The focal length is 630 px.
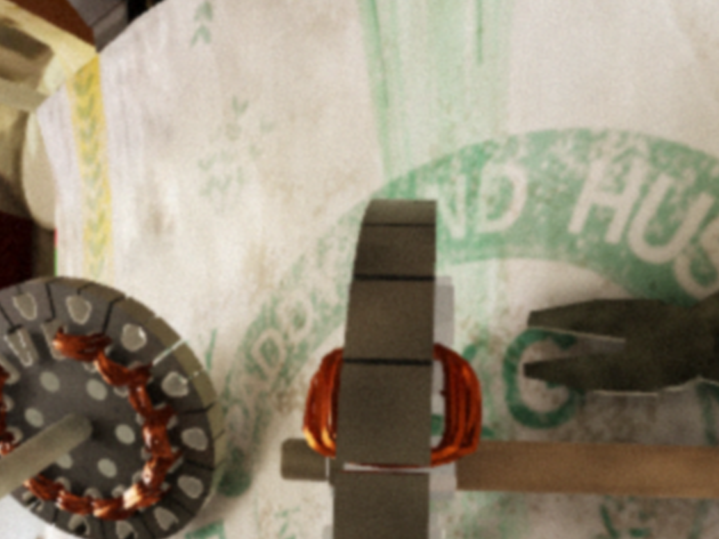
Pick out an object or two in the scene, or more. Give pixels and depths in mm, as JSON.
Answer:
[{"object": "dark wound stator", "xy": [42, 396], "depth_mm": 273}]

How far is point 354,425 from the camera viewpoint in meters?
0.092

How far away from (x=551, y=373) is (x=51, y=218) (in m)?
1.061

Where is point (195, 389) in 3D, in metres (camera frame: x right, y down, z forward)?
(-0.063, 0.050, 0.250)

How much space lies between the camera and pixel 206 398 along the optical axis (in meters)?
0.253

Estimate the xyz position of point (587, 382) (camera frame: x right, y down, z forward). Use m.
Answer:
(0.064, 0.033, 0.167)

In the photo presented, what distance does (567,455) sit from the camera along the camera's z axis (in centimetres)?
13.9

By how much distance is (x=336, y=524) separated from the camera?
8.8 cm

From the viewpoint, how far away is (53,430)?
256mm

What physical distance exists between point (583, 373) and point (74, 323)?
0.640 ft

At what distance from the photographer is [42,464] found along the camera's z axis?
0.800 feet

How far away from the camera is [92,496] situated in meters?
0.279

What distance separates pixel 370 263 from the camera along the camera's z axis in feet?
0.358
